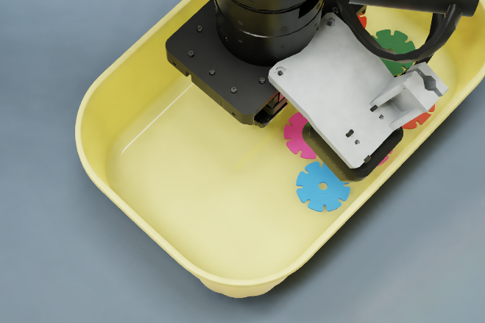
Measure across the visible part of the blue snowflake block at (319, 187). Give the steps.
Real size ≈ 3.3 cm
Edge pixels: (300, 172), (341, 205)
Size in the image = √((341 − 300)² + (205 − 172)²) = 53 px
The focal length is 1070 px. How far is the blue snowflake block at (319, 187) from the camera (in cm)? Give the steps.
Depth = focal length × real size / size in the image = 1070 × 3.3 / 53 = 66.6 cm
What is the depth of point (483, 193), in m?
0.657
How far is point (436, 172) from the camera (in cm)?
66.3
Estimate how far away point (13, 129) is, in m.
0.689
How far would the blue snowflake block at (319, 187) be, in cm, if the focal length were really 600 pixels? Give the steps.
Depth = focal length × real size / size in the image = 600 × 3.3 / 53 = 37.4 cm
